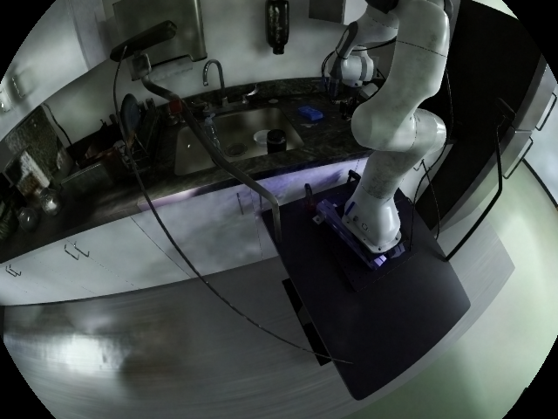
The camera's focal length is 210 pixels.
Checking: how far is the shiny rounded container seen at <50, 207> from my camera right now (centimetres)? It's about 55.6 cm away.
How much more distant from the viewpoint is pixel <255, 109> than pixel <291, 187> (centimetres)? Roughly 15.3 cm.
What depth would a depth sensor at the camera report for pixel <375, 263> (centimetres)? Roughly 57.6 cm.
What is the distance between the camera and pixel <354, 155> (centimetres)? Depth: 79.3 cm.
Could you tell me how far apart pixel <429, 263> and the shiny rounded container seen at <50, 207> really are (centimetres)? About 161.8 cm, straight-line.
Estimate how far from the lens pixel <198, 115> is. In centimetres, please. Estimated at 98.2 cm.
